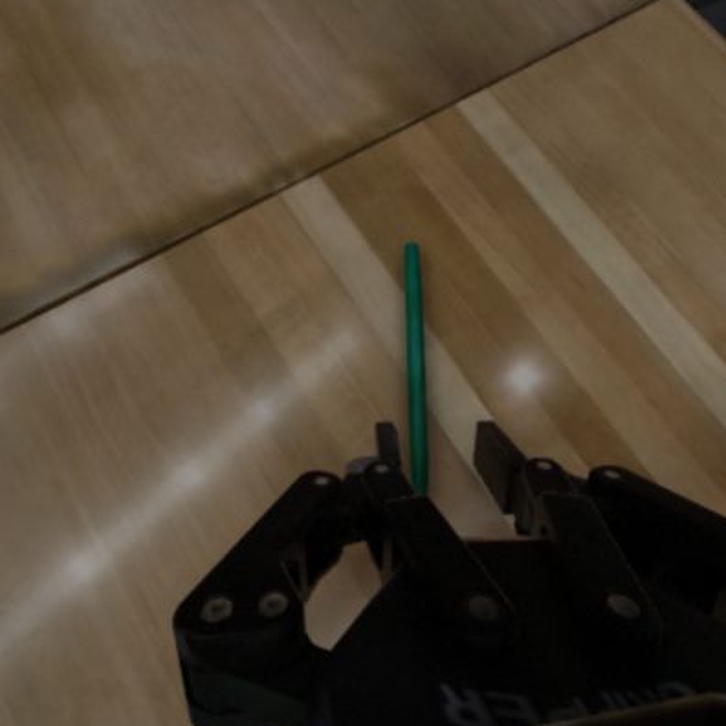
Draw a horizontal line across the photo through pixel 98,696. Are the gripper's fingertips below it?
Nope
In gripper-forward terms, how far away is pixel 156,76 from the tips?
Approx. 15.9 centimetres
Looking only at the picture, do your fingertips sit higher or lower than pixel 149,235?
Lower
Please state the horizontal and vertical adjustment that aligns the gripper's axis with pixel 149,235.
Left: 15.1 centimetres, up: 8.7 centimetres
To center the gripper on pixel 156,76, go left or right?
Left
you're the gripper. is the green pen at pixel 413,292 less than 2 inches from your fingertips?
Nope
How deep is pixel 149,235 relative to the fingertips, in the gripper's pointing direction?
Approx. 9.6 centimetres
